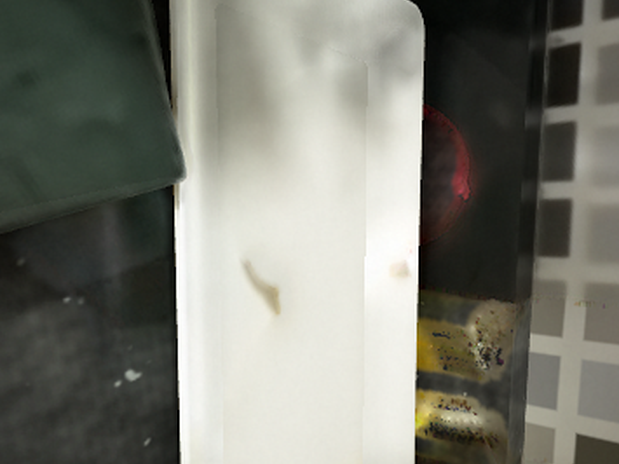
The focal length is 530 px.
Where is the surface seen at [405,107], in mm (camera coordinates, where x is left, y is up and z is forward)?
(-41, 53, 232)

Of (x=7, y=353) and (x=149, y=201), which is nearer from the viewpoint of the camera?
(x=7, y=353)

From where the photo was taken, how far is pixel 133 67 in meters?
0.117

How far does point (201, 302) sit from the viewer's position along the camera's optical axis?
0.504 feet

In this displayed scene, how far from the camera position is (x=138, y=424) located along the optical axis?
0.480ft

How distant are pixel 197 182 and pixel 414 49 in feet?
0.419

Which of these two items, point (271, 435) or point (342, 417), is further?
point (342, 417)

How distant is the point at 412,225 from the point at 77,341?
0.488 feet

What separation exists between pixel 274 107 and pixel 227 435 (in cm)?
11.0

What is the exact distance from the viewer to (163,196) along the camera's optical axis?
153 mm

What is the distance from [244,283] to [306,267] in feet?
0.102

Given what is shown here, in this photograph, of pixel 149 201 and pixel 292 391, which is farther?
pixel 292 391

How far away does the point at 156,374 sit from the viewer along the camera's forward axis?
151 millimetres

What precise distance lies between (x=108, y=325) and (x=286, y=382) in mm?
73

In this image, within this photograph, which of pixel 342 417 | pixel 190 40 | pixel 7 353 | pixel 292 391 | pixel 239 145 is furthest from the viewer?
pixel 342 417

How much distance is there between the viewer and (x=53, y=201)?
10.3cm

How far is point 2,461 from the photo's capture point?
0.119 meters

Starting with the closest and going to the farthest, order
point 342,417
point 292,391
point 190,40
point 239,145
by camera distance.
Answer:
point 190,40 → point 239,145 → point 292,391 → point 342,417

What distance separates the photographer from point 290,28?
0.614 ft

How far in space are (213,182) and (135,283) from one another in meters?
0.038

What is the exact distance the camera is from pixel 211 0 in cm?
16.0

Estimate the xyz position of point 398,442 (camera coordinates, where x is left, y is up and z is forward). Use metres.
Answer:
(-0.041, -0.096, 0.236)

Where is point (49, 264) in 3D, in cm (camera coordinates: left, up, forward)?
(6.3, -0.8, 12.8)
